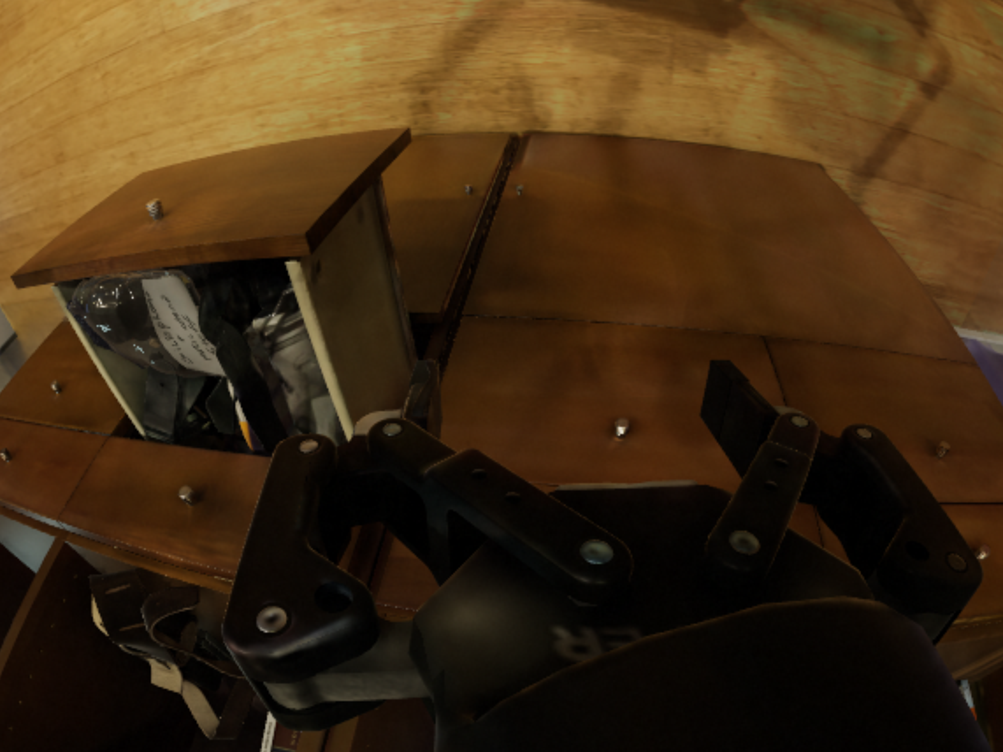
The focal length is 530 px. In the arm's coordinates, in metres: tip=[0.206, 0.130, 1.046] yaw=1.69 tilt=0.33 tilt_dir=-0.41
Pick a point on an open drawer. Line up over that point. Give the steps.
Open drawer: pixel (346, 204)
Spot straight below the gripper: (580, 33)
Gap right in the picture ≈ -0.155 m
Gap up in the picture ≈ -0.034 m
Picture right, in the arm's axes = (cos(yaw), sin(yaw)) = (cos(1.69), sin(1.69)) = (-0.119, 0.993)
Picture up, in the arm's axes = (-sin(yaw), cos(yaw)) = (-0.993, -0.119)
Move = gap right × picture right + gap up × picture up = -0.155 × (-0.119, 0.993) + (-0.034) × (-0.993, -0.119) = (0.052, -0.150) m
Goal = tip + move = (0.206, 0.130) + (0.052, -0.150) = (0.258, -0.020) m
Distance to move = √(0.052² + (-0.150)²) = 0.159 m
Already lined up (within 0.02 m)? 0.159 ≥ 0.02, so no
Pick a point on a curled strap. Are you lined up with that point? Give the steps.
Curled strap: pixel (164, 643)
Spot straight below the gripper: (580, 33)
Gap right in the picture ≈ -0.310 m
Gap up in the picture ≈ -0.304 m
Picture right, in the arm's axes = (cos(yaw), sin(yaw)) = (cos(1.69), sin(1.69)) = (-0.119, 0.993)
Picture up, in the arm's axes = (-sin(yaw), cos(yaw)) = (-0.993, -0.119)
Move = gap right × picture right + gap up × picture up = -0.310 × (-0.119, 0.993) + (-0.304) × (-0.993, -0.119) = (0.339, -0.272) m
Goal = tip + move = (0.206, 0.130) + (0.339, -0.272) = (0.545, -0.142) m
Distance to move = √(0.339² + (-0.272)²) = 0.435 m
Lined up (within 0.02 m)? 0.435 ≥ 0.02, so no
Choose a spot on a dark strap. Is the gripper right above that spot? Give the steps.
Dark strap: pixel (211, 317)
Spot straight below the gripper: (580, 33)
Gap right in the picture ≈ -0.295 m
Gap up in the picture ≈ -0.127 m
Picture right, in the arm's axes = (cos(yaw), sin(yaw)) = (cos(1.69), sin(1.69)) = (-0.119, 0.993)
Picture up, in the arm's axes = (-sin(yaw), cos(yaw)) = (-0.993, -0.119)
Move = gap right × picture right + gap up × picture up = -0.295 × (-0.119, 0.993) + (-0.127) × (-0.993, -0.119) = (0.161, -0.278) m
Goal = tip + move = (0.206, 0.130) + (0.161, -0.278) = (0.367, -0.148) m
Distance to move = √(0.161² + (-0.278)²) = 0.321 m
Lined up (within 0.02 m)? 0.321 ≥ 0.02, so no
